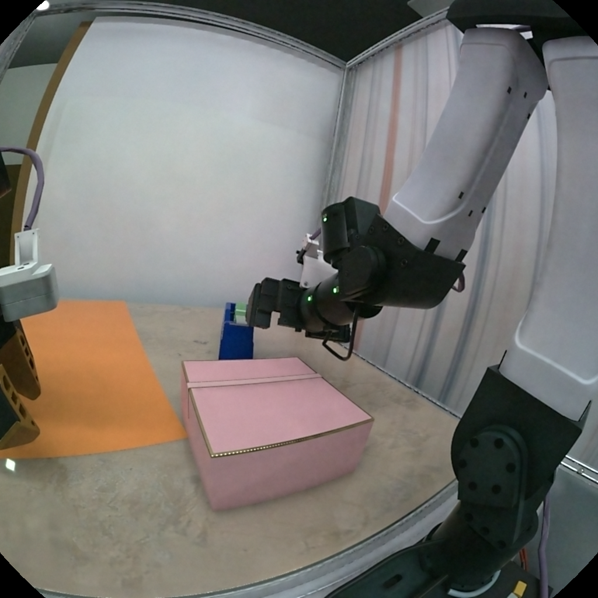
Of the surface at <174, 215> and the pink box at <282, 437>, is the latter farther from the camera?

no

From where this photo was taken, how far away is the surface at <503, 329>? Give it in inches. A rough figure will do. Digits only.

14

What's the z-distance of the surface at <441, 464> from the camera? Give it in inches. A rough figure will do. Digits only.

9

